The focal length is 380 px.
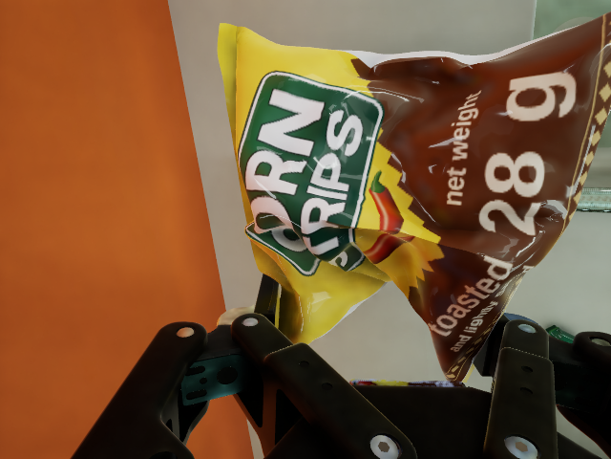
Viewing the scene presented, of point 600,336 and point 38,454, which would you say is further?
point 38,454

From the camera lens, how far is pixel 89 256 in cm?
19.7

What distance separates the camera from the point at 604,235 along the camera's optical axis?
1.976 ft

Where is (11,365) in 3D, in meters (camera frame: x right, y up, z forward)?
(-0.130, -0.060, 0.169)

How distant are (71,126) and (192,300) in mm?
135

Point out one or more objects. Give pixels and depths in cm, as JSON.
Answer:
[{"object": "chips bag", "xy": [440, 191], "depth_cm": 10.4}]

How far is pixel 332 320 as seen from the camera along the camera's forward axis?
0.137m

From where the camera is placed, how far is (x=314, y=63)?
0.118 metres

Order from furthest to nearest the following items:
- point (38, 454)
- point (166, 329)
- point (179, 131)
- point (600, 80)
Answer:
point (179, 131)
point (38, 454)
point (166, 329)
point (600, 80)

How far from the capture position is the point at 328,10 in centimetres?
18.6

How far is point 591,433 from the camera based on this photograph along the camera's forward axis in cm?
11.0

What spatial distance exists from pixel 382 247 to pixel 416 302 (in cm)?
2.2

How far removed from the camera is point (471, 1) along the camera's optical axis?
0.513 ft

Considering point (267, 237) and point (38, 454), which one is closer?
point (267, 237)

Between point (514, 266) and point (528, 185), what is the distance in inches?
0.80

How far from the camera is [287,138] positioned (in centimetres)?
11.7

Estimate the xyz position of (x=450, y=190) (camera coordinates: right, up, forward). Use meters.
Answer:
(0.039, 0.010, 0.102)
